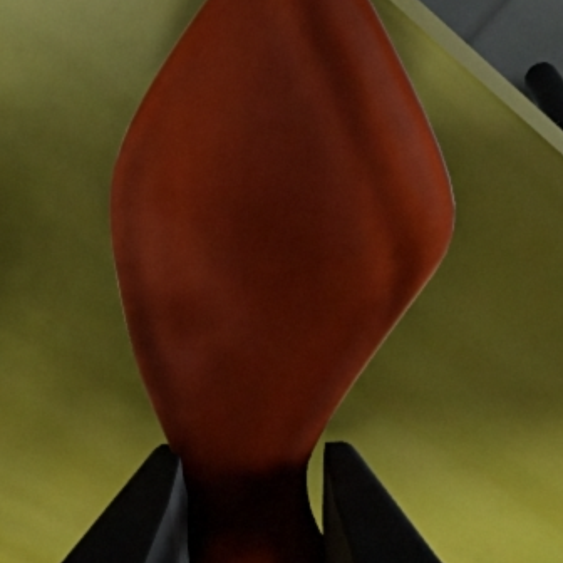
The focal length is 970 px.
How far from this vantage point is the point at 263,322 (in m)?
0.092

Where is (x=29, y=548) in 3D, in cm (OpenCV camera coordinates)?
(-4.6, 4.9, 17.3)

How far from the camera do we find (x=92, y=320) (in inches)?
5.81

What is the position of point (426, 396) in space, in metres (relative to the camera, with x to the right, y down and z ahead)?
(0.023, 0.019, 0.156)

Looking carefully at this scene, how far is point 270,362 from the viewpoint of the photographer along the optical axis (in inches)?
3.75

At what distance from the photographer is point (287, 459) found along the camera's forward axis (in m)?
0.105

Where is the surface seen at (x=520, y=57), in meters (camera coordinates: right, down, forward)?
(0.214, -0.200, 0.892)

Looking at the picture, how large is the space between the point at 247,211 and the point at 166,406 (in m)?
0.026

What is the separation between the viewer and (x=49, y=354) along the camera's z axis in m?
0.151

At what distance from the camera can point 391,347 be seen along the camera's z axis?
15.1cm

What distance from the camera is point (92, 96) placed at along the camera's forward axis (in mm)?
129

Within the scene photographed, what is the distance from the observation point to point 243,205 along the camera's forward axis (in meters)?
0.086

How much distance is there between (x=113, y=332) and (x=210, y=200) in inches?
2.64

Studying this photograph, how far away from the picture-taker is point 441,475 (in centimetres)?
16.5
